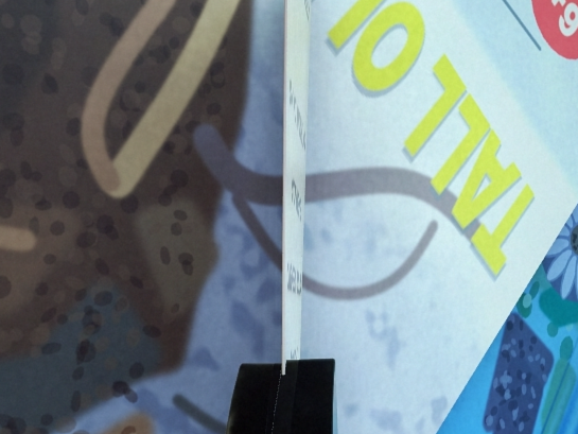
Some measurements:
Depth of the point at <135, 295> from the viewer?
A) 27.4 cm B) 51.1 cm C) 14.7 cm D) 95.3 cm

C

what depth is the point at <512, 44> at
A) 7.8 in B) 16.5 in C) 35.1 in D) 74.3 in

A

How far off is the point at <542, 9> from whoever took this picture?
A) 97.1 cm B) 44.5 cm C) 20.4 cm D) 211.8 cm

C

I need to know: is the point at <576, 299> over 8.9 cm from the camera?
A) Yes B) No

A

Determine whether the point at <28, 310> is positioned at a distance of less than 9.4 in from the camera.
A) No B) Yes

B

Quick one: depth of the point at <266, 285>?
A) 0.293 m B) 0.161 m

B

